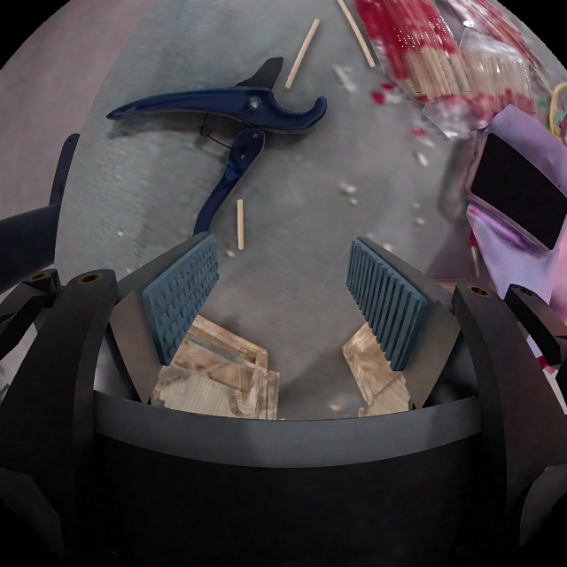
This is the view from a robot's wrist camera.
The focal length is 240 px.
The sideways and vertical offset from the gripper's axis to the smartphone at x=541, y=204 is 29.9 cm right and 5.5 cm up.
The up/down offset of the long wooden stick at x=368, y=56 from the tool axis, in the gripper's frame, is 16.3 cm up.
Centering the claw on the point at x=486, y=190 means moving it 20.8 cm right and 5.1 cm up.
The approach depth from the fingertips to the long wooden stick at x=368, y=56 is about 10.4 cm.
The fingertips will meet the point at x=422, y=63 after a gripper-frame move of 12.7 cm right, 16.5 cm up and 9.5 cm forward.
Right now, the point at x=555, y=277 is 40.7 cm from the gripper tips.
